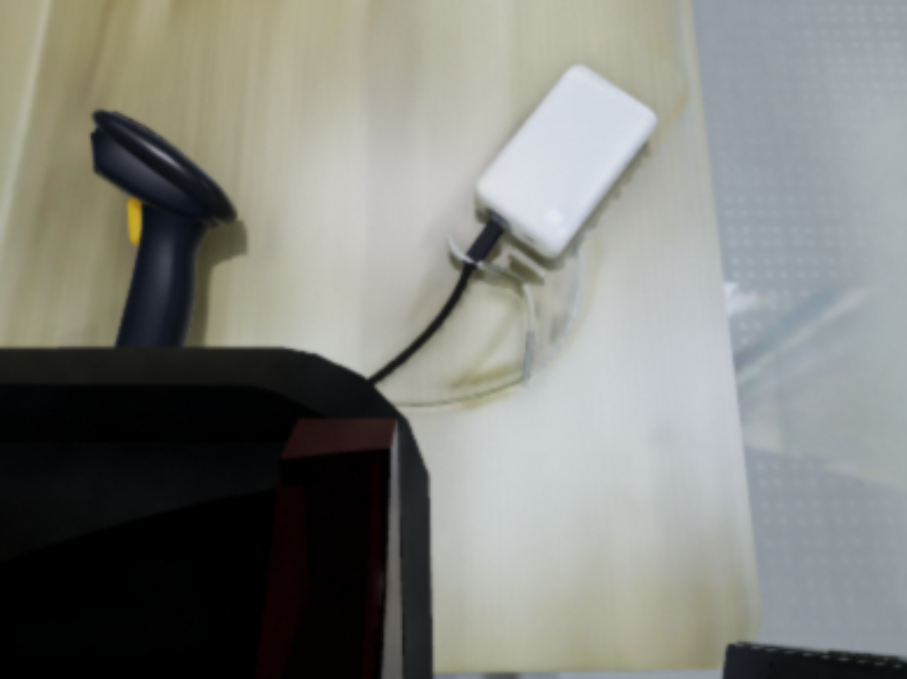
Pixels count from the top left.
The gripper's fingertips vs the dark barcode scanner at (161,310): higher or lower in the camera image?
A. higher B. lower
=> B
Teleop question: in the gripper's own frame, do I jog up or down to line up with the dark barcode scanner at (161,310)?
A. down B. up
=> A
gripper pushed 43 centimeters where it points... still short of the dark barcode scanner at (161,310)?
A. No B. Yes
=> A
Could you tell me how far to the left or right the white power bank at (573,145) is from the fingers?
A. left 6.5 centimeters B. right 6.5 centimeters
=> B
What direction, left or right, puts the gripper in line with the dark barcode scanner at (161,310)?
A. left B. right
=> A
